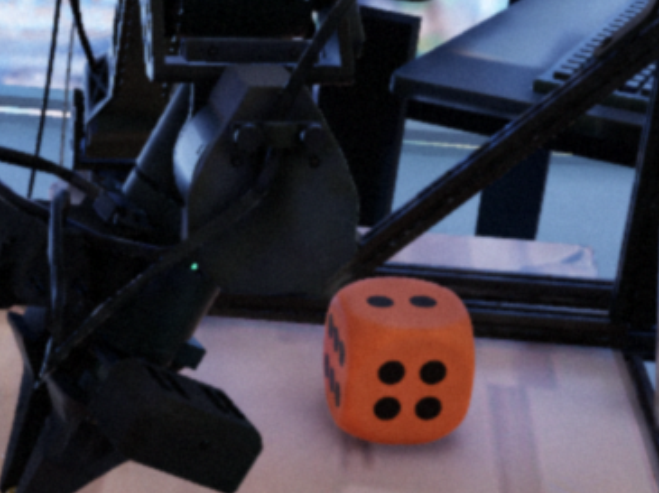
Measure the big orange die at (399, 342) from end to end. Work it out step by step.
True size ≈ 10.7 cm
Edge pixels: (399, 278), (399, 443)
Size in pixels = 443 - 278 = 165 px
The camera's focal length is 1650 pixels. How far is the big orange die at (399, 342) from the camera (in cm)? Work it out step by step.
Depth = focal length × true size / size in pixels = 1650 × 10.7 / 165 = 107.0 cm
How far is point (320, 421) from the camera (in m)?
1.048
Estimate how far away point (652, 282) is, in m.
1.118
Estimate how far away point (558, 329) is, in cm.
115.4
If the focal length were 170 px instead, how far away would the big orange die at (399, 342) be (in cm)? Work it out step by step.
Depth = focal length × true size / size in pixels = 170 × 10.7 / 165 = 11.0 cm
